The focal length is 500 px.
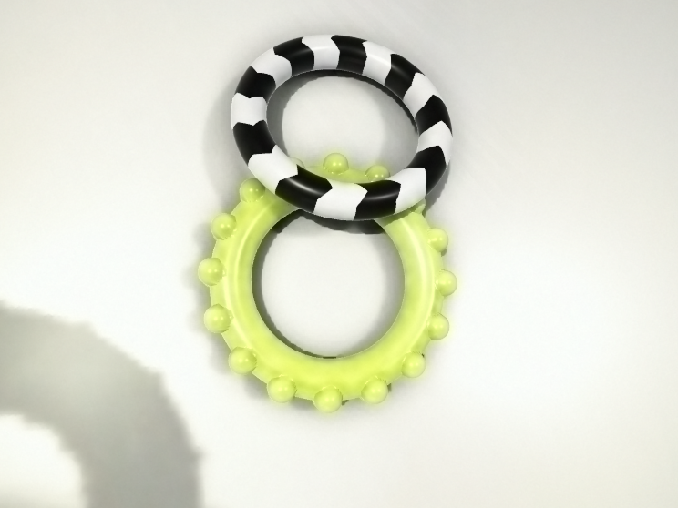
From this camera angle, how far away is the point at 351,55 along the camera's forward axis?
142 millimetres

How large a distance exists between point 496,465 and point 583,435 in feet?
0.09

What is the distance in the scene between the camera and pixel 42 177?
5.16 inches

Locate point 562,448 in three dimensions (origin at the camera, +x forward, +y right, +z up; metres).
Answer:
(0.143, 0.063, -0.055)

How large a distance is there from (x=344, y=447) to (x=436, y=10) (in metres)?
0.14

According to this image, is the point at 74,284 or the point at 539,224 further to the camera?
the point at 539,224

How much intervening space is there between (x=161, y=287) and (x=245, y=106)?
52 millimetres

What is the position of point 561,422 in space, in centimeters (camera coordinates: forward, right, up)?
(14.4, 6.4, -4.8)

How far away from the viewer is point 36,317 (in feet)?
0.41

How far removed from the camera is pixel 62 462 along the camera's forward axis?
12.1cm

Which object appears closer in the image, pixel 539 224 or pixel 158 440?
pixel 158 440

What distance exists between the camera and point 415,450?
0.446 ft

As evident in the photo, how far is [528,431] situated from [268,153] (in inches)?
4.13

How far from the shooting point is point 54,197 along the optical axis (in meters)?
0.13

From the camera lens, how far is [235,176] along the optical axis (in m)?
0.14

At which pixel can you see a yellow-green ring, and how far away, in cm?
(230, 232), 12.5 cm

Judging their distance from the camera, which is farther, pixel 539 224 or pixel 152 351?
pixel 539 224

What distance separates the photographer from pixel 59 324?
126 mm
